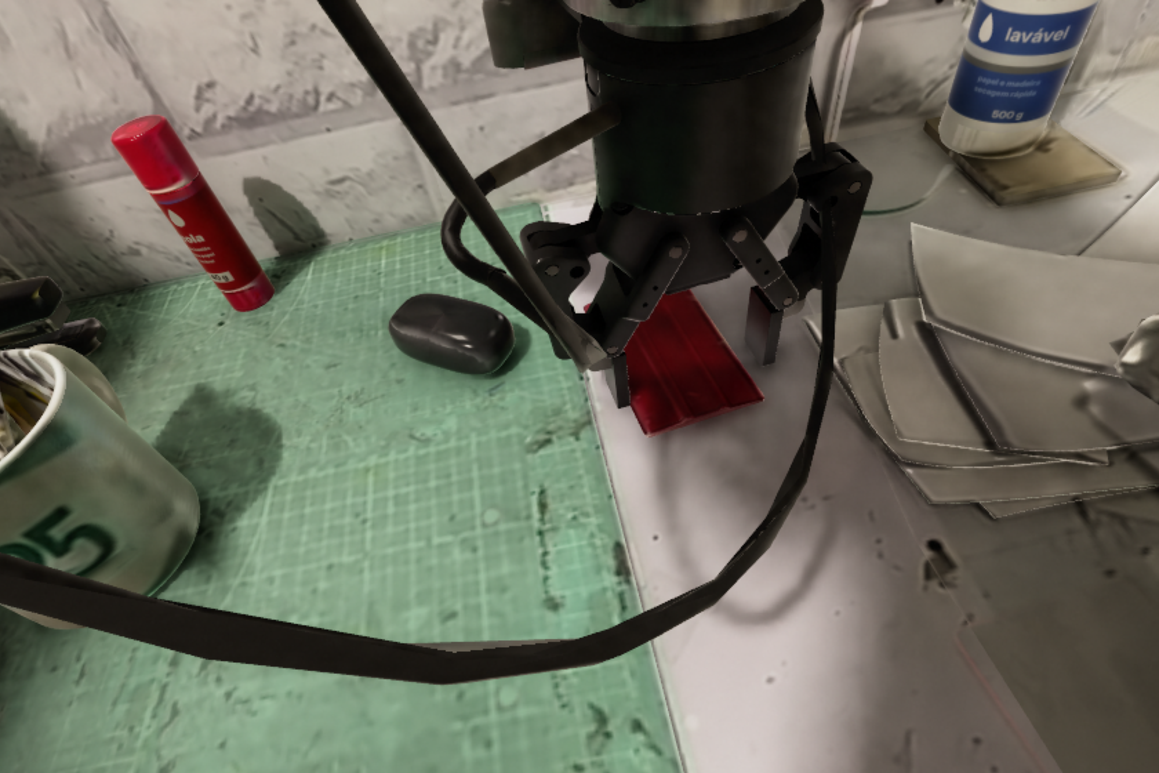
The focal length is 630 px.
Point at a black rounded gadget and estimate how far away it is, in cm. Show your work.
Position in the image: (479, 351)
Endpoints: (390, 318), (513, 349)
Apparent size = √((513 − 390)² + (349 − 318)²) = 127 px
True size ≈ 7.0 cm
Distance from the camera = focal length × true size ÷ apparent size = 630 × 7.0 ÷ 127 = 34.7 cm
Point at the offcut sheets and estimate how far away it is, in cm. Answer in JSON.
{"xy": [1090, 420], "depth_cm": 26.4}
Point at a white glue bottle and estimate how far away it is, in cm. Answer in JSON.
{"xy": [1002, 109], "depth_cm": 37.4}
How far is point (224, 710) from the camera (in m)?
0.246
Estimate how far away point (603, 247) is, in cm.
24.7
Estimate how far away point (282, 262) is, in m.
0.444
